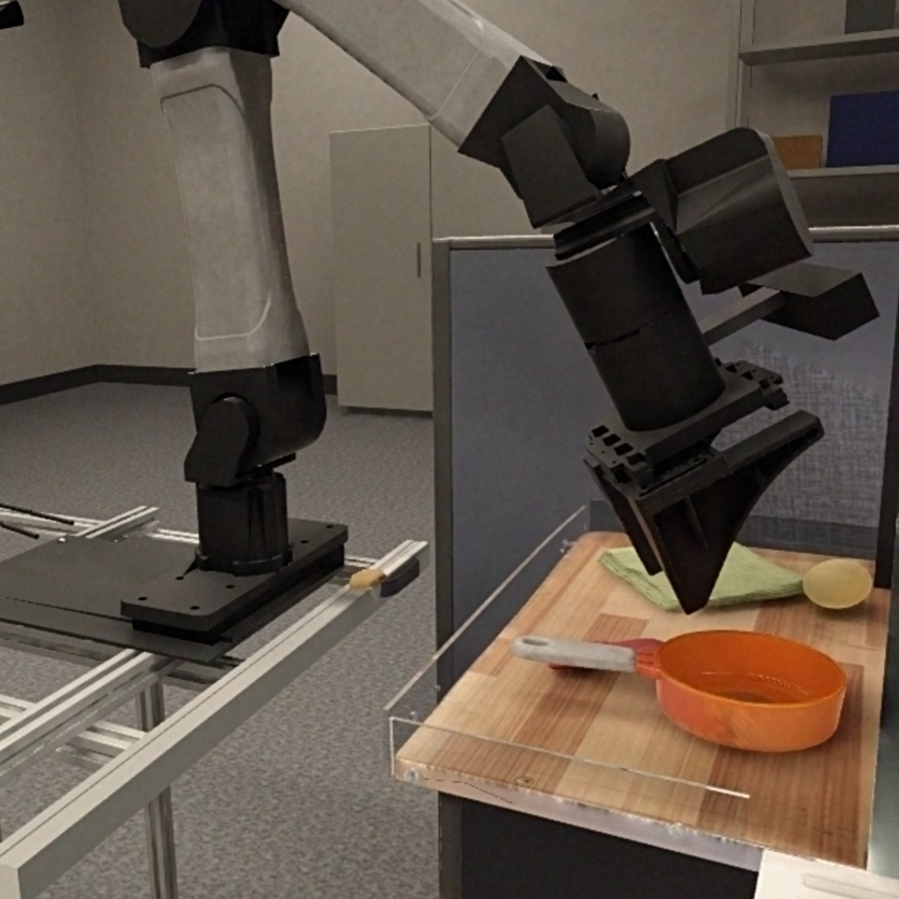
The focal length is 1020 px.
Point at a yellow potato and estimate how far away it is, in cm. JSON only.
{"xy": [827, 580], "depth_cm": 63.7}
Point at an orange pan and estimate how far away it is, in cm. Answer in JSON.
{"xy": [759, 671], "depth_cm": 55.5}
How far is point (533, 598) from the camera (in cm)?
68.8
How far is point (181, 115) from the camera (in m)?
0.633
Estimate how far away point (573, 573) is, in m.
0.732
